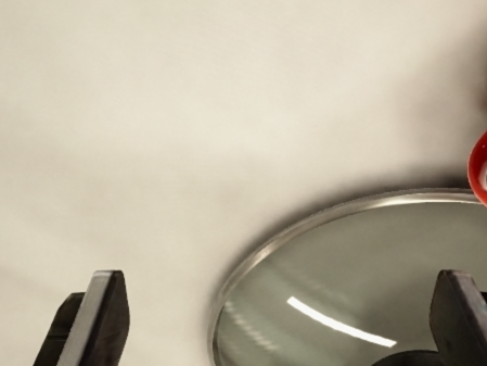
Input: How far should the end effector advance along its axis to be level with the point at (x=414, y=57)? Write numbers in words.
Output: One hundred eight millimetres
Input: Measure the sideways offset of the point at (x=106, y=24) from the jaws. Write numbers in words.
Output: Seventy-one millimetres to the left
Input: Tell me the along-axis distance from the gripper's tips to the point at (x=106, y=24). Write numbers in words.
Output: One hundred eight millimetres
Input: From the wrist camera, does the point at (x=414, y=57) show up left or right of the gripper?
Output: Right
